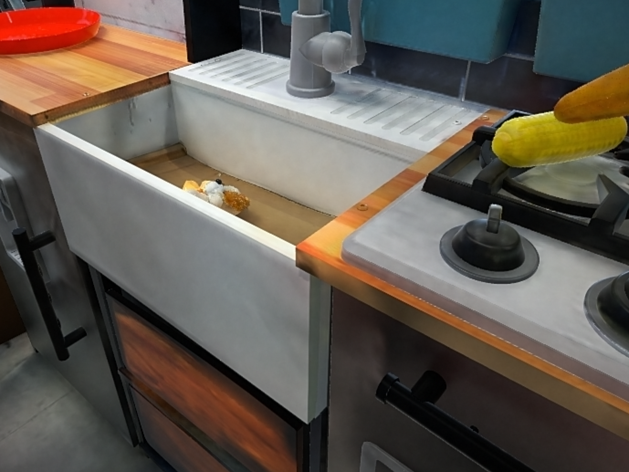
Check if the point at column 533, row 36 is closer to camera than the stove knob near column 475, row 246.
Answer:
No
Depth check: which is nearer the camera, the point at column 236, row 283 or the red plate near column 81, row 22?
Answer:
The point at column 236, row 283
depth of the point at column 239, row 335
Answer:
409 mm
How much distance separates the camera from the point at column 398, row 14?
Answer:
467 mm
